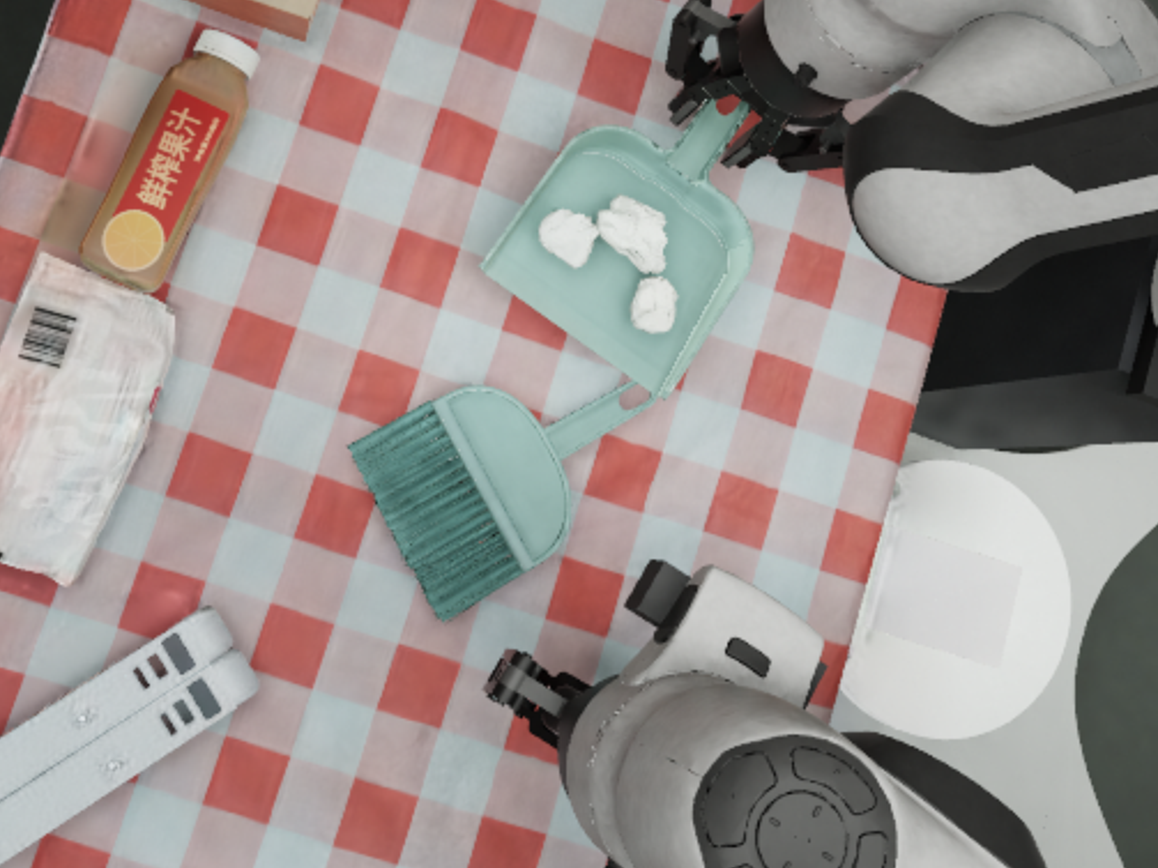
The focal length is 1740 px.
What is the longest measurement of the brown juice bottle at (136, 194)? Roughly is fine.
15 cm
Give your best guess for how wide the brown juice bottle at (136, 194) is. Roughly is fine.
5 cm
